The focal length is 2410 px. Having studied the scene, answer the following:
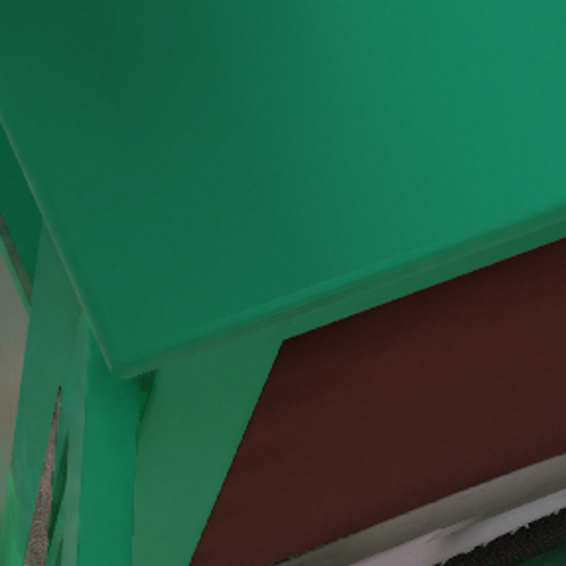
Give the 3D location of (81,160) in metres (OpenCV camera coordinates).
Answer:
(-0.056, -0.034, 0.665)

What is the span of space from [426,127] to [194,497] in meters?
0.22

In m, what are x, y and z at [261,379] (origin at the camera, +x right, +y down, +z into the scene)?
(-0.007, 0.030, 0.751)

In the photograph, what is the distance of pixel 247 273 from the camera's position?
65.9cm

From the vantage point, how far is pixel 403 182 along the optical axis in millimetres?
677

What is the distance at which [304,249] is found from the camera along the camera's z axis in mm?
665

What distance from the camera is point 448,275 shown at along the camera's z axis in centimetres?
73.5

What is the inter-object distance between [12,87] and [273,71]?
0.07 m

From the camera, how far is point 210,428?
777 mm

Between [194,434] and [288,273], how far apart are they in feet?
0.42

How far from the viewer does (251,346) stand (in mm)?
714

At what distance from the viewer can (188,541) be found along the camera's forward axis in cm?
90.5

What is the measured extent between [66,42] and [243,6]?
53mm

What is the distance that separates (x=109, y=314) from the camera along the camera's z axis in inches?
25.52

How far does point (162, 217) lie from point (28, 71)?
0.188 ft

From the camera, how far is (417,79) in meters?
0.69

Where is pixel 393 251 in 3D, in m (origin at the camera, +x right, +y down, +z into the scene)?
(0.030, -0.009, 0.668)

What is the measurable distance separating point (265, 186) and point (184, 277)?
0.04 meters
